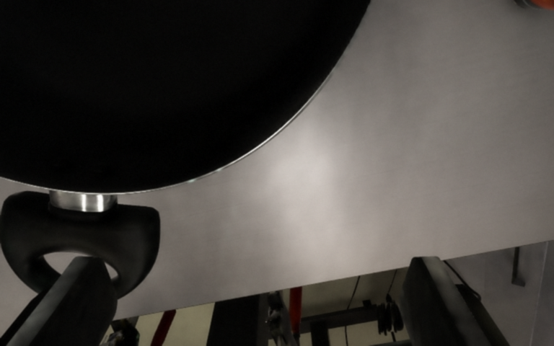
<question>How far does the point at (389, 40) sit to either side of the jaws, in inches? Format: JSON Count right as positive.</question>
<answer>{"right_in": 3.2}</answer>
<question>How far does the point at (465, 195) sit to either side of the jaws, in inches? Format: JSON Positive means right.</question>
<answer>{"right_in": 6.4}</answer>
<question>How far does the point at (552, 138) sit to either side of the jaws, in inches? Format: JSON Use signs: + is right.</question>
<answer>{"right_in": 8.4}</answer>
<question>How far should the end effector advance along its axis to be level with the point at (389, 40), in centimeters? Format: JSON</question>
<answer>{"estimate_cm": 15.0}</answer>
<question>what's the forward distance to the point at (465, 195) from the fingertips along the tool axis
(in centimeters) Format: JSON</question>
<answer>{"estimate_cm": 14.9}</answer>
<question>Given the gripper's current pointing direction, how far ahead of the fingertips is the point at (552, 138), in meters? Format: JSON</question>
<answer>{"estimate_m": 0.148}</answer>
